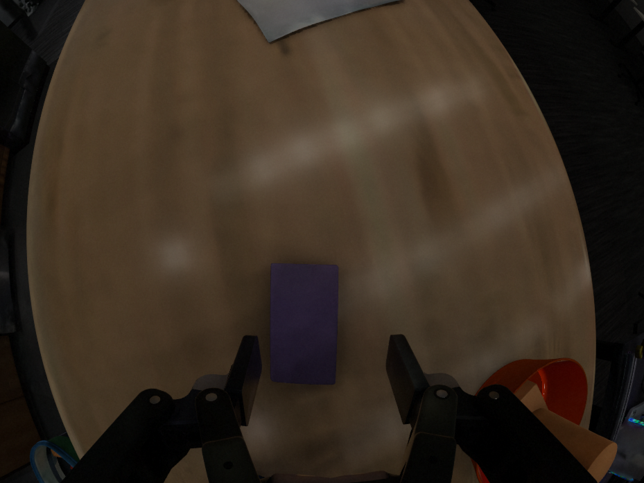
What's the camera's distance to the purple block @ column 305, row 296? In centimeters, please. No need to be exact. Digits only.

15

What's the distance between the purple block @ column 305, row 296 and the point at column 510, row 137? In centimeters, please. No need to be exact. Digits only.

23

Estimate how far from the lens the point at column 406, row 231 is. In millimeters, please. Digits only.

198

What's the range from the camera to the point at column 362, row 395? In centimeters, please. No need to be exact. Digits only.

18

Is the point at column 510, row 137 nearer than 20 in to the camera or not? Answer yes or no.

Yes.

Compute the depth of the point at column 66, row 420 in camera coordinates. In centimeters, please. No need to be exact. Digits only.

17

